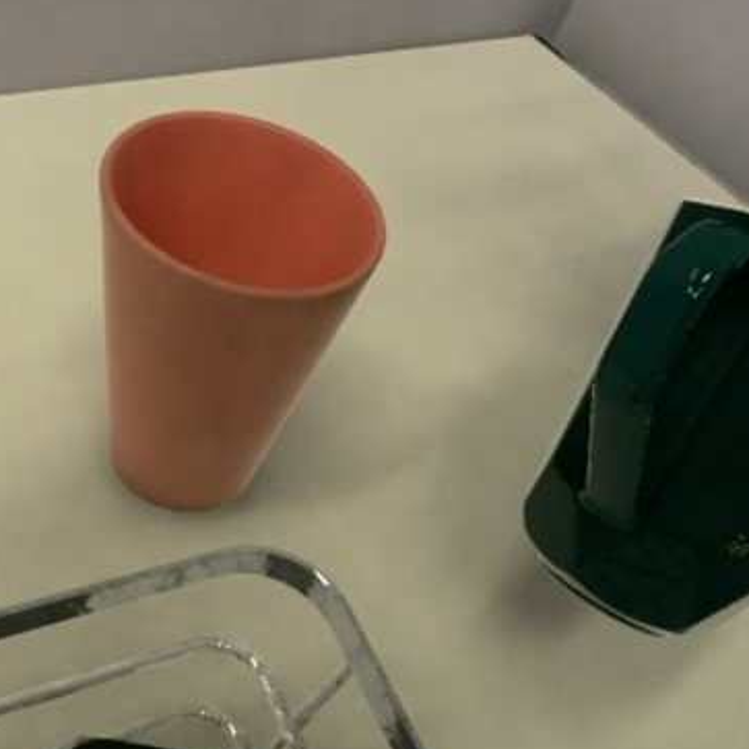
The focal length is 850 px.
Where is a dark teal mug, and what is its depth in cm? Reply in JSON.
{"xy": [653, 471], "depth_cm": 22.6}
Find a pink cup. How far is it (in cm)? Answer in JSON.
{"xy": [197, 362], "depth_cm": 25.7}
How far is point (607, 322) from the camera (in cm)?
49.3
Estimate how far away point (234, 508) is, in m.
0.346
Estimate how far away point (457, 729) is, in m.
0.313
